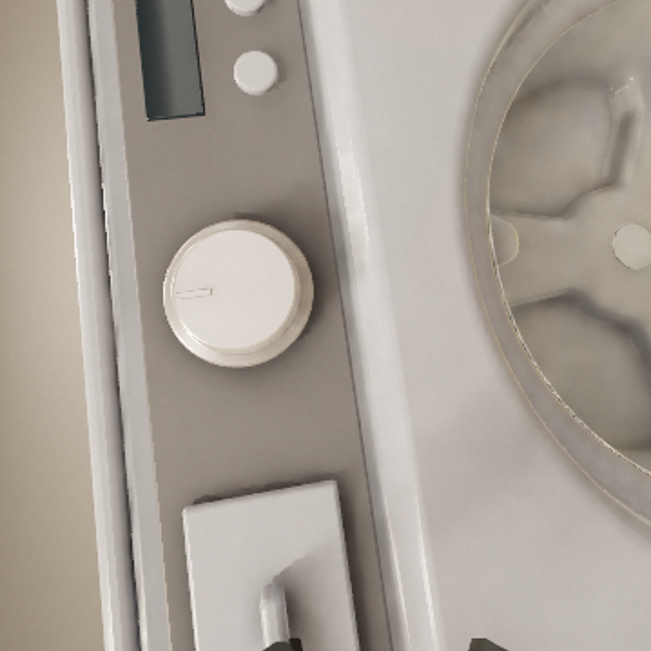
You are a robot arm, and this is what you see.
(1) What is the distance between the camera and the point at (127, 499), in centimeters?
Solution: Close to 19.1 cm.
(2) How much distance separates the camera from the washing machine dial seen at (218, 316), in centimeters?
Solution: Estimated at 17.0 cm.
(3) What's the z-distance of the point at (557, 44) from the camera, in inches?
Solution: Estimated at 9.5 in.
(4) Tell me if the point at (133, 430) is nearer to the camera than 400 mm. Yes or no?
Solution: Yes
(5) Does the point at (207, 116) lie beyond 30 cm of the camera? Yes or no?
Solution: No
